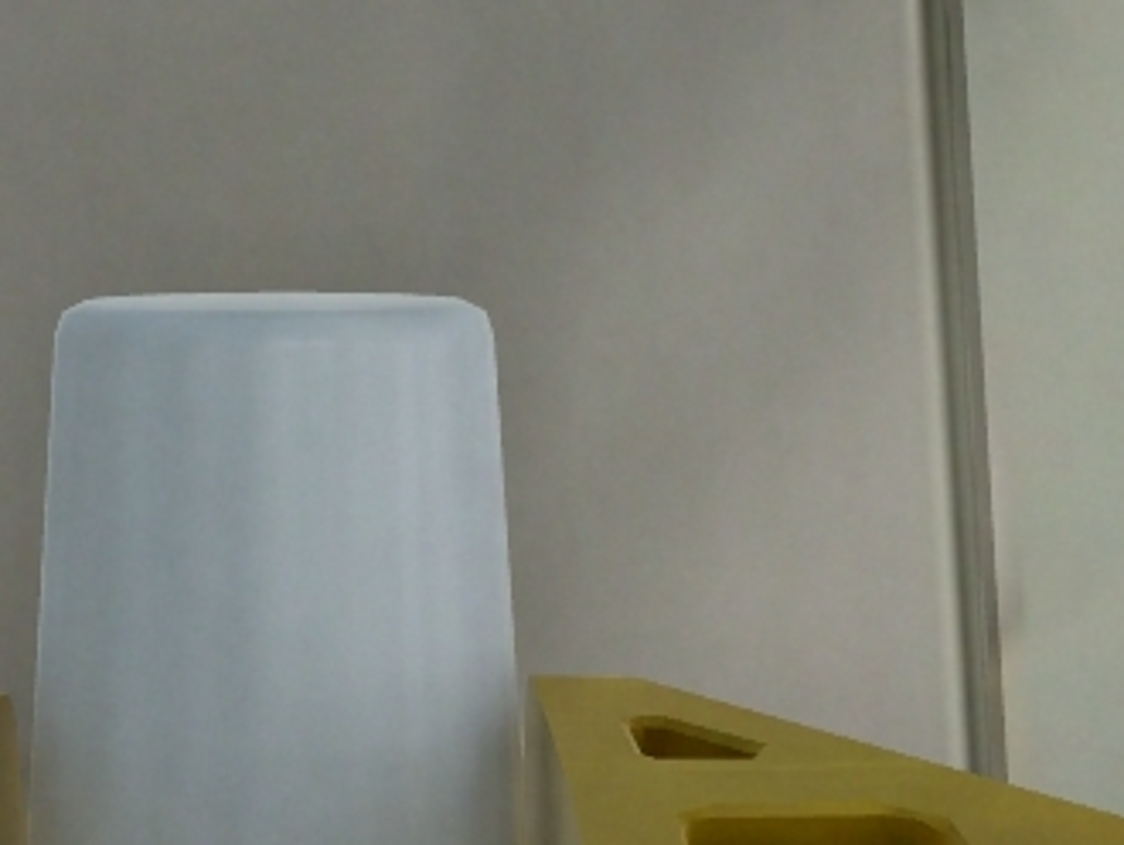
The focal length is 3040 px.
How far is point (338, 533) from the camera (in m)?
0.131
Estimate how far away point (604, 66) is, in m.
0.196
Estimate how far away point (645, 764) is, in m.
0.129
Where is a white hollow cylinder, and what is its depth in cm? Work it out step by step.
Pixel: (311, 461)
Edges: (38, 652), (514, 652)
Apparent size = 514 − 38 = 476 px
True size ≈ 2.2 cm
Distance = focal length × true size ÷ apparent size = 3040 × 2.2 ÷ 476 = 14.1 cm
